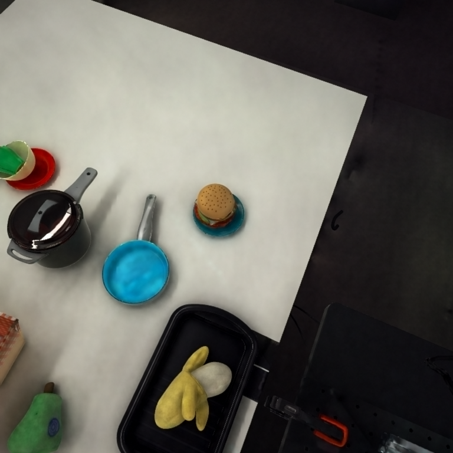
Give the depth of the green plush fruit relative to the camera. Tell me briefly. It's roughly 51.4 centimeters from the lens.
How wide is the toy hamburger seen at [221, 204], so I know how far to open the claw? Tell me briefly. That'd be about 8.1 centimeters.
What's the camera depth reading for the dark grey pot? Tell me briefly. It's about 60.3 centimeters away.
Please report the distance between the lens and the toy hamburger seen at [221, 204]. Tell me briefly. Approximately 65.1 centimeters.
